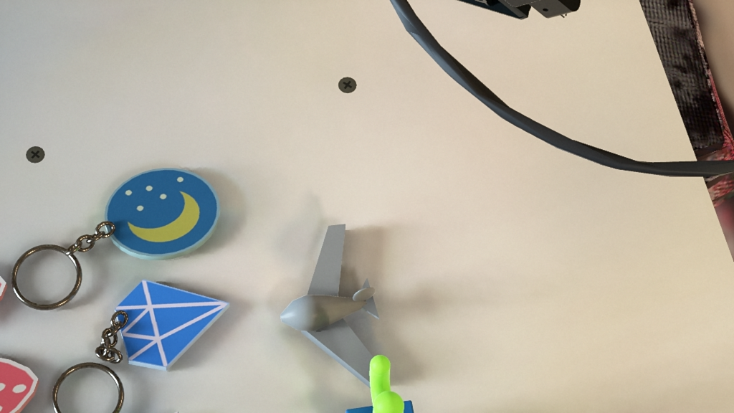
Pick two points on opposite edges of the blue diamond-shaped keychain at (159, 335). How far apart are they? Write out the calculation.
Physical size ≈ 3.6 cm
Edges: (151, 368), (173, 287)
Size in the image = √((173 − 151)² + (368 − 287)²) = 84 px
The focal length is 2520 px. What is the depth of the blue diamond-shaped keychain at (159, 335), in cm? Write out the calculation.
Distance = focal length × physical size / size in the image = 2520 × 3.6 / 84 = 108.0 cm
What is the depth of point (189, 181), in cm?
107.2
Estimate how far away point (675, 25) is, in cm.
143.2
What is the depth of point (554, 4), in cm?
100.3
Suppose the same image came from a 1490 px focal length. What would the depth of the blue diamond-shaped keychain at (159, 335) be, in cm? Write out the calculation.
Distance = focal length × physical size / size in the image = 1490 × 3.6 / 84 = 63.9 cm
